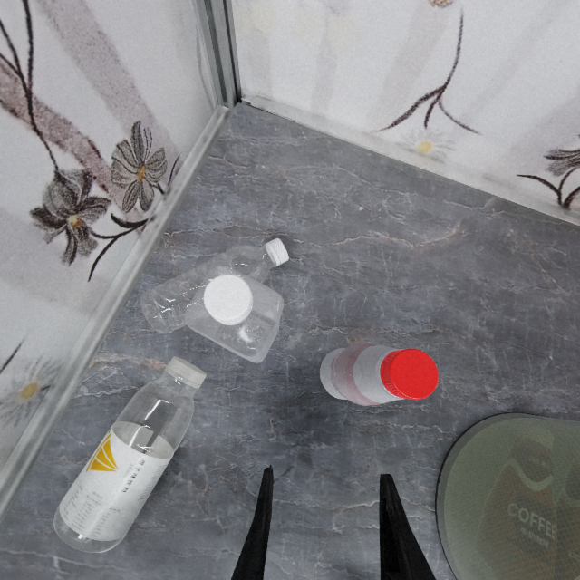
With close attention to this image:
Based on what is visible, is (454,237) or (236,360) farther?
(454,237)

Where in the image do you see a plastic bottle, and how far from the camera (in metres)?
[343, 364], 0.269 metres

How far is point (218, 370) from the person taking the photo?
1.216 feet

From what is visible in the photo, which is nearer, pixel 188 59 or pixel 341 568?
pixel 341 568

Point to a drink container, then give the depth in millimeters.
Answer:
[131,446], 286 millimeters

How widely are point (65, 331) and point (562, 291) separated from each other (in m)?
0.632

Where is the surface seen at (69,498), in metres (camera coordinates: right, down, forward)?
(-0.196, 0.185, 0.280)

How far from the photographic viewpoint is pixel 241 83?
0.487 m

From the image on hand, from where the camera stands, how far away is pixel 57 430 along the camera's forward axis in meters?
0.347

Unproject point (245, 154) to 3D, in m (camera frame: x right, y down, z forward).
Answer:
(-0.064, -0.193, 0.448)

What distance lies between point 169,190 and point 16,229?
8.59 inches

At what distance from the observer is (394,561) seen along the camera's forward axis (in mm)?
224

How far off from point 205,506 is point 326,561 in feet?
0.454

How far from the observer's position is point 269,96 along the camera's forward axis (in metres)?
0.493

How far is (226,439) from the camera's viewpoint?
352mm

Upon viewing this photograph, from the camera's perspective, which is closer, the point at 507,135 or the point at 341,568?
the point at 341,568

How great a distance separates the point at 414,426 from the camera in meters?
0.365

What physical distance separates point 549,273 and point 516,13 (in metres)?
0.302

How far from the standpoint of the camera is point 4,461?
0.361m
